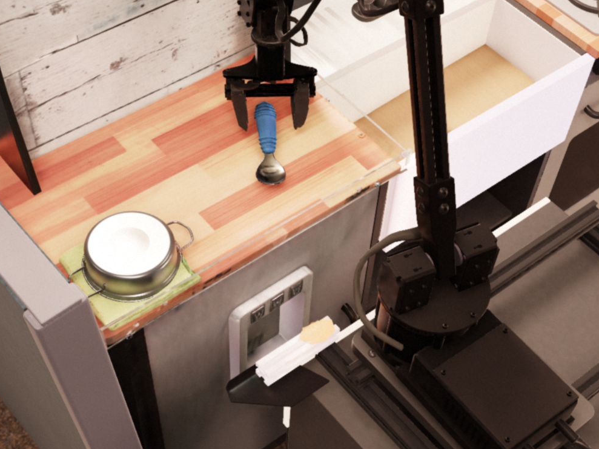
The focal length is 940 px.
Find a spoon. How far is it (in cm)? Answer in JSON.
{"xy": [267, 136], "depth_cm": 103.0}
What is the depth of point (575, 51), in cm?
118.7
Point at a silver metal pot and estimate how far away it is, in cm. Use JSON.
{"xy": [154, 257], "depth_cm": 89.4}
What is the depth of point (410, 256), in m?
0.770
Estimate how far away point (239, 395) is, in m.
0.908
